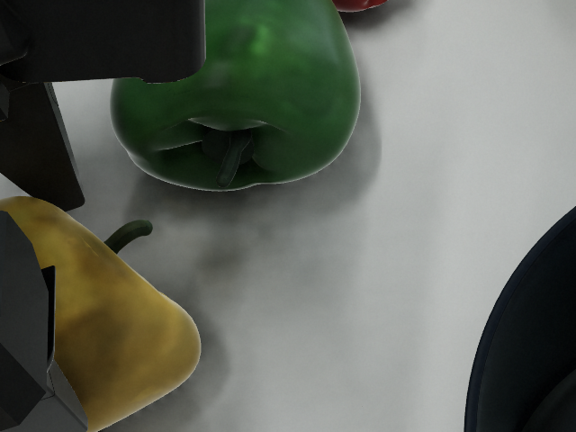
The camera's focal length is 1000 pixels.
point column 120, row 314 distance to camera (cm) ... 28.5
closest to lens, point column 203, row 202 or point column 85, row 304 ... point column 85, row 304
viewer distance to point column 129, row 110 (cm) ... 32.9
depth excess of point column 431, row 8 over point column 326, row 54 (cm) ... 7.5
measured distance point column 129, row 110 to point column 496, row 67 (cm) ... 14.6
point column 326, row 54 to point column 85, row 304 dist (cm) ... 11.8
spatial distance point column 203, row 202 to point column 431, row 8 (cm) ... 12.8
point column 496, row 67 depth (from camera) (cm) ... 38.6
